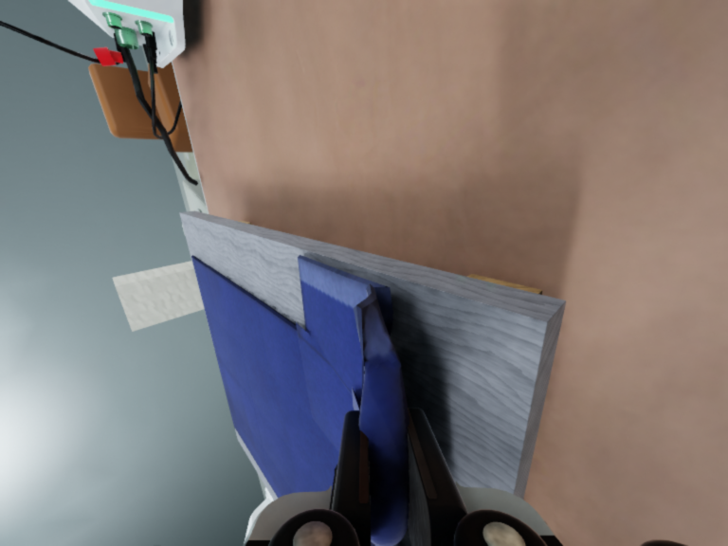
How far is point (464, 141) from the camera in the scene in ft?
0.530

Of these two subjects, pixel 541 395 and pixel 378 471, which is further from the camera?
pixel 541 395

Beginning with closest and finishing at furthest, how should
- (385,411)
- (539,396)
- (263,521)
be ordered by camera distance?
(263,521) → (385,411) → (539,396)

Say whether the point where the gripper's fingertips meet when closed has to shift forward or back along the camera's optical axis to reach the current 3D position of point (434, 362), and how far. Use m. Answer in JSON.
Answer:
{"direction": "forward", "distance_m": 0.039}

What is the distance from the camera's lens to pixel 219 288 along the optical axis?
13.02 inches

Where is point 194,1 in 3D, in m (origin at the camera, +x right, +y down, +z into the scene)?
(-0.218, -0.349, 0.365)

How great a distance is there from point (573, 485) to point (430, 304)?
15.9 cm

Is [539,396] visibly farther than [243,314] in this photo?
No

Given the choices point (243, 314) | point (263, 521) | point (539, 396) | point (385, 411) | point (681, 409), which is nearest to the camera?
point (263, 521)

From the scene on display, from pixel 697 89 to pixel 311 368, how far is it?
8.63 inches

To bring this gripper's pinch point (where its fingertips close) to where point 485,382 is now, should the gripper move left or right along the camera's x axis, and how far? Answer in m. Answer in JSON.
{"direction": "right", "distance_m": 0.039}

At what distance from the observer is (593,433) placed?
152mm

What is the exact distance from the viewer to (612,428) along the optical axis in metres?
0.145

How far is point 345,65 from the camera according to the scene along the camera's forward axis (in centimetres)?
21.1

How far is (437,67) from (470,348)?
156 mm

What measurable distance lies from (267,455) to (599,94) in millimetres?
461

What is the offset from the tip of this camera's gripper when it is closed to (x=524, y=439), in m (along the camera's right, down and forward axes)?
(0.050, 0.009, 0.018)

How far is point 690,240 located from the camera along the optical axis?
0.109 metres

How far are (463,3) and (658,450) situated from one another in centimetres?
23.8

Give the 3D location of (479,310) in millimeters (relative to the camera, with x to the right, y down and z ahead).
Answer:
(39, 13, 97)

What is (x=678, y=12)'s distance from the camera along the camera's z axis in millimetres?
98

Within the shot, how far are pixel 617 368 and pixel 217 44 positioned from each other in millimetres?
495

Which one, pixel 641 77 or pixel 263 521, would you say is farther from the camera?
pixel 641 77

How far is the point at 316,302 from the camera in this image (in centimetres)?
16.2

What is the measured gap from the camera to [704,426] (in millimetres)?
120

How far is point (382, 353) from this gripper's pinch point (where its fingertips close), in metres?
0.025

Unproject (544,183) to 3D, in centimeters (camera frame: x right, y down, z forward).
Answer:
(8.8, -4.4, 13.9)
